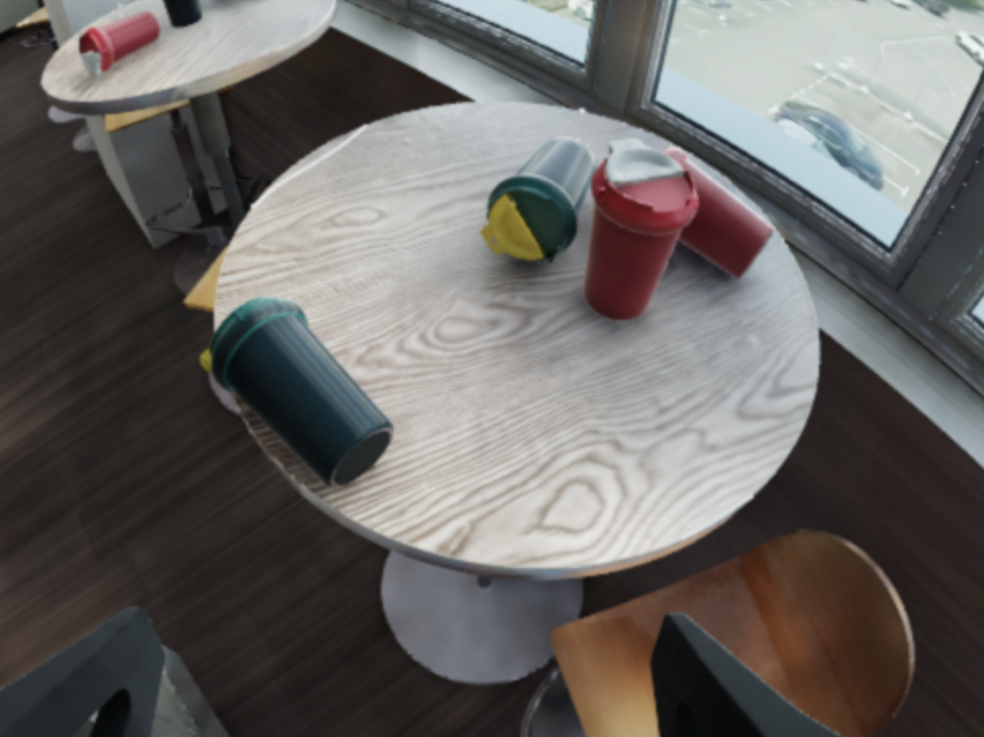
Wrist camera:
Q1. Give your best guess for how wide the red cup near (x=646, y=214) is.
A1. It's about 7.1 cm across.

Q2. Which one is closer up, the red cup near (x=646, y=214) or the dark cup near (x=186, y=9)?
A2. The red cup sits closer.

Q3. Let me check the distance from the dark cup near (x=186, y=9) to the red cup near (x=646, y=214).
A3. About 98.9 cm.

